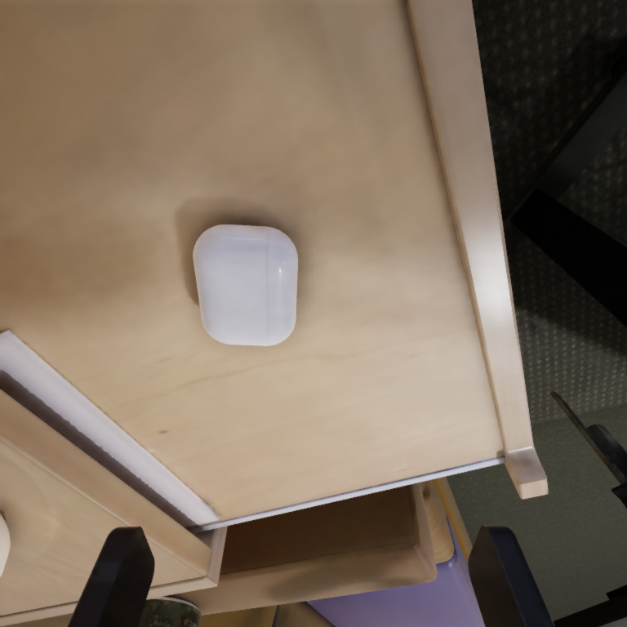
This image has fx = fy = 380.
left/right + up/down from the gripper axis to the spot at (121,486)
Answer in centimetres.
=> left by 13.0 cm; down by 12.7 cm
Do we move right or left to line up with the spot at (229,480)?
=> left
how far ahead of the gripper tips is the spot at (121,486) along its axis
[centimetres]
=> 9.3 cm
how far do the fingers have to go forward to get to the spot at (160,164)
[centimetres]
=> 9.2 cm
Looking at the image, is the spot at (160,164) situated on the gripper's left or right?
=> left
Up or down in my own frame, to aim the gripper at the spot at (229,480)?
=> down
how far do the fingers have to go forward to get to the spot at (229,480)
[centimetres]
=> 11.4 cm
